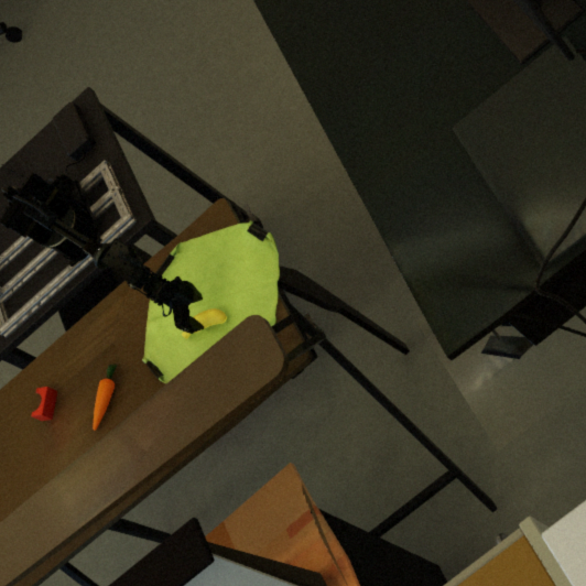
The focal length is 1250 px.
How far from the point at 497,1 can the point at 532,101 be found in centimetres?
27.0

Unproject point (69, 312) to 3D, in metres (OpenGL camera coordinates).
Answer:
(-0.516, -0.044, -2.905)

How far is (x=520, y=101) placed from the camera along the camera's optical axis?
2.170 meters

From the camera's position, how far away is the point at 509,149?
2.143 m

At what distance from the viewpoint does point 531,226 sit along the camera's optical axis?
2.056 meters

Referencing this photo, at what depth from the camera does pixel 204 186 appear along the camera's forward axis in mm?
3125

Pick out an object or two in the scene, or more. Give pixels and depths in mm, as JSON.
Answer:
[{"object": "power supply brick", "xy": [76, 123], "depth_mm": 2735}]

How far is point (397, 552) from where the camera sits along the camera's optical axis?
2495mm

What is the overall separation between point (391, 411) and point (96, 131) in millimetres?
897

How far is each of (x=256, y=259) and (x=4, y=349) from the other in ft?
2.141

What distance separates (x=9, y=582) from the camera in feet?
7.058

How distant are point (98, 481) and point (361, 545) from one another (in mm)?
536

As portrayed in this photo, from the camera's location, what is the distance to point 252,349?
2.048 meters

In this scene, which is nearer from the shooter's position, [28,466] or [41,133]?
[28,466]

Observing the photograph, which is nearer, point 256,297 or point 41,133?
point 256,297

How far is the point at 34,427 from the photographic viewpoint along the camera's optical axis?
2459 mm

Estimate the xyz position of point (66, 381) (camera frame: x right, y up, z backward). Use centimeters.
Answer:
(-44.2, -17.3, -246.0)
